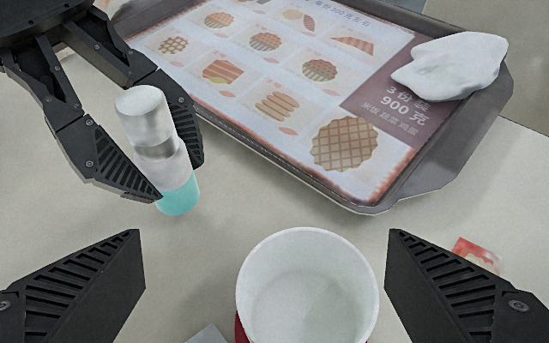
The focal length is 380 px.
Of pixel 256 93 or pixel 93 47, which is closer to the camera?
pixel 93 47

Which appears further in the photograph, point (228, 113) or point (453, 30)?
point (453, 30)

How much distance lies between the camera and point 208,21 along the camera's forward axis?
0.50 meters

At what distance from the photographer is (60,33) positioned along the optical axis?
26.5cm

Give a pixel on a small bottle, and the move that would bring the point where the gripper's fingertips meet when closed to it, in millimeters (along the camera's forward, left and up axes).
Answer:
[177, 200], offset (111, 68, 8)

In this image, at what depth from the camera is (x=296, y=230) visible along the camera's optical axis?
0.23 metres

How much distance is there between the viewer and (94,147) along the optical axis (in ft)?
0.82

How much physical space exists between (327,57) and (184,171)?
0.810 ft

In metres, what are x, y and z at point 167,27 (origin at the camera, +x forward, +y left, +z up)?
(0.490, 0.138, 0.187)

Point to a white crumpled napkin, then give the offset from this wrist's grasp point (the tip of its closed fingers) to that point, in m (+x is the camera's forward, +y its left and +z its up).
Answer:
(475,69), offset (0.197, -0.200, 0.129)

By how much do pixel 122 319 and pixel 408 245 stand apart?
105 millimetres

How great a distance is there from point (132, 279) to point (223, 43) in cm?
37.4

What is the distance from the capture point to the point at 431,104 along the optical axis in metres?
0.39

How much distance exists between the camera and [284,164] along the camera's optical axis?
322 millimetres

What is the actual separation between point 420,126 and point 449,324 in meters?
0.30

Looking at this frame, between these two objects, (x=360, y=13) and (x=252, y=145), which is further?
(x=360, y=13)

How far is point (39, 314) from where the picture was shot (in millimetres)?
102

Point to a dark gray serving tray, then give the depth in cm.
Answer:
(471, 123), 34.7 cm

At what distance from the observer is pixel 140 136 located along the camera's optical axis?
23.2 centimetres

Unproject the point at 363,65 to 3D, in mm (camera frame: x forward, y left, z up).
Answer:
(426, -100, 119)
